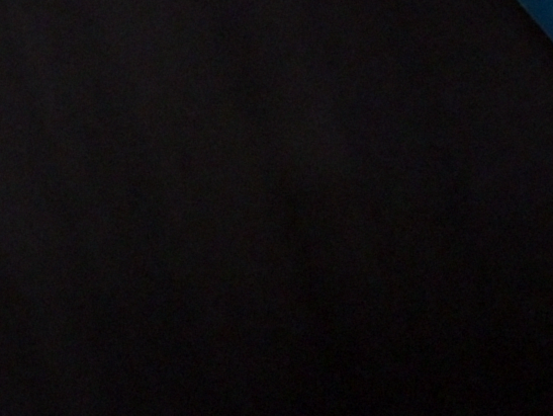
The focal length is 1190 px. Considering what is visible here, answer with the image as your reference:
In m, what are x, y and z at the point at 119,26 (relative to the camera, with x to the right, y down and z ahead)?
(-0.018, -0.020, 0.134)

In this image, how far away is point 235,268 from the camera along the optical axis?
13.8 centimetres

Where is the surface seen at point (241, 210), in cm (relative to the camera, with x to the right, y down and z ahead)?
(-0.4, 0.0, 13.7)

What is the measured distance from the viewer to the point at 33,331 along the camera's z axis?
0.451 feet

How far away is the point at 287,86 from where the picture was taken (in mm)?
136

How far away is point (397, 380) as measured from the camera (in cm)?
14.0

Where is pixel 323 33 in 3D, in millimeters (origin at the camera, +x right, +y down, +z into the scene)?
(5, -20, 135)

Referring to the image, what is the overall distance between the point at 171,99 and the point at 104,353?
3.1 centimetres

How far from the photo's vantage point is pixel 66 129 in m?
0.135

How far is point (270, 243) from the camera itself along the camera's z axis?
0.138m

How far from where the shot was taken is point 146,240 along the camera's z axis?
0.449 feet

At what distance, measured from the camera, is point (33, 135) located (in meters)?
0.135

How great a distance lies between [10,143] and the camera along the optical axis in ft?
0.443
